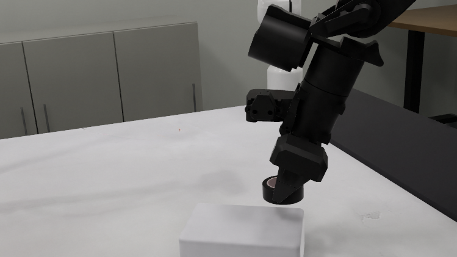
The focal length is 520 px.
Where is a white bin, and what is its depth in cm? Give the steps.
Position in the image: (257, 229)
Endpoints: (178, 240), (304, 246)
Size in the image = sqrt((304 - 178)^2 + (246 - 240)^2) = 126 px
Real size: about 15.6 cm
Depth = focal length * real size / size in the image = 520 * 15.6 / 126 = 64.4 cm
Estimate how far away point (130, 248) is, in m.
0.759
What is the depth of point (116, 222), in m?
0.840
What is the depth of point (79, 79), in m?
2.378
